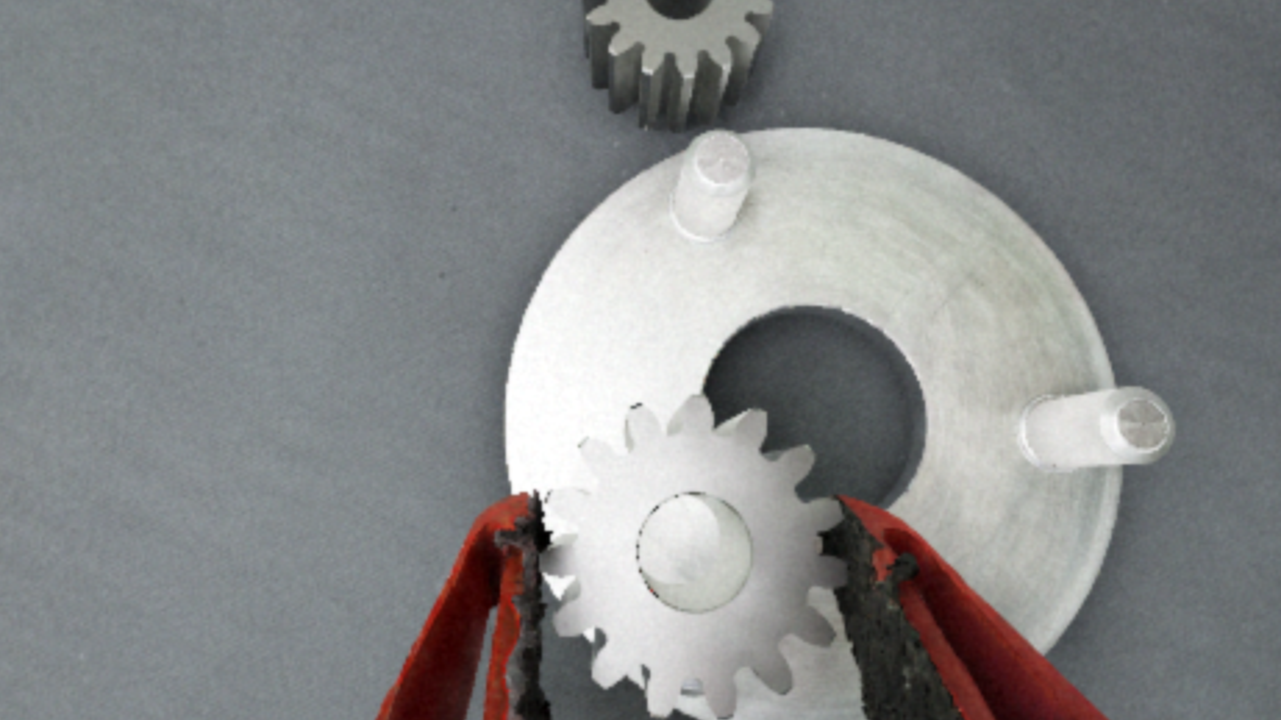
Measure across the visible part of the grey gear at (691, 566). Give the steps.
Actual span: about 3.7 cm
Edge pixels: (691, 395), (691, 678)
Span in pixels = 678 - 395 = 283 px
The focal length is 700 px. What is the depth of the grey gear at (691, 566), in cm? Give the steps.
Distance from the camera = focal length * actual span / span in pixels = 700 * 3.7 / 283 = 9.2 cm
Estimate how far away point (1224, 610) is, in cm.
15.7
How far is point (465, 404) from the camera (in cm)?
16.3
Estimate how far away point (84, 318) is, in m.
0.165
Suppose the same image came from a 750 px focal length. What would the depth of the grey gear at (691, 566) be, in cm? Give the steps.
Distance from the camera = focal length * actual span / span in pixels = 750 * 3.7 / 283 = 9.8 cm
